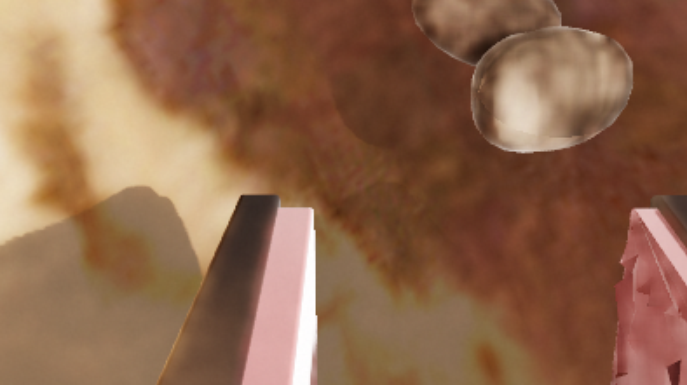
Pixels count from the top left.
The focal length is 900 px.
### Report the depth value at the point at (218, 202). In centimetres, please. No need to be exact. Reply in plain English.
In camera coordinates, the point at (218, 202) has a depth of 10 centimetres.

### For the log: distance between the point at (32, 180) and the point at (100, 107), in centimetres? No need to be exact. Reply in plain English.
The straight-line distance between the point at (32, 180) and the point at (100, 107) is 1 centimetre.

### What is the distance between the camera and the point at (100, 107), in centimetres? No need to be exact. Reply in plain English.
The depth of the point at (100, 107) is 9 centimetres.

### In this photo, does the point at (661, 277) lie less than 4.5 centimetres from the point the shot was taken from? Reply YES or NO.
NO

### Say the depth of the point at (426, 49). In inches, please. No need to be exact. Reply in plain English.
Relative to the camera, the point at (426, 49) sits at a depth of 4 inches.

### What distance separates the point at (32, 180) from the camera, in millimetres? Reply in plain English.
Looking through the camera, the point at (32, 180) is about 91 millimetres away.

